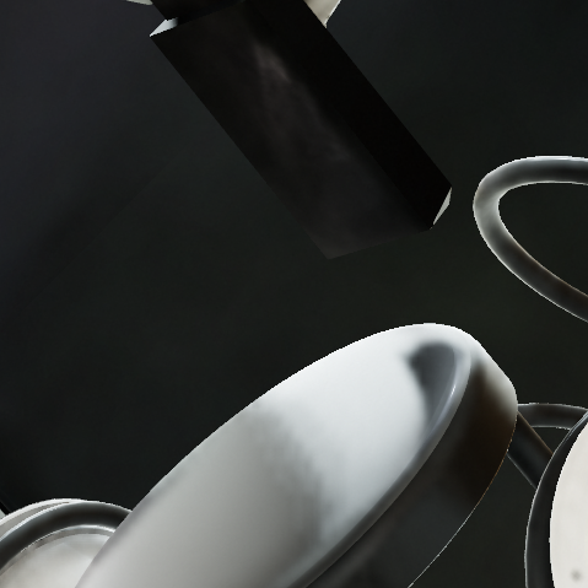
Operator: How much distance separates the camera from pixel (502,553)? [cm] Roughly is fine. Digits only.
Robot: 105
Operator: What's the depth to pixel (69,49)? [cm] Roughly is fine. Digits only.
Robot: 100
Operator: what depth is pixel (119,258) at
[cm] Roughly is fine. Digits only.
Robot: 101
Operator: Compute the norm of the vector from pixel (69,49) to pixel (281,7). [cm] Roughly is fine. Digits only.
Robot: 47
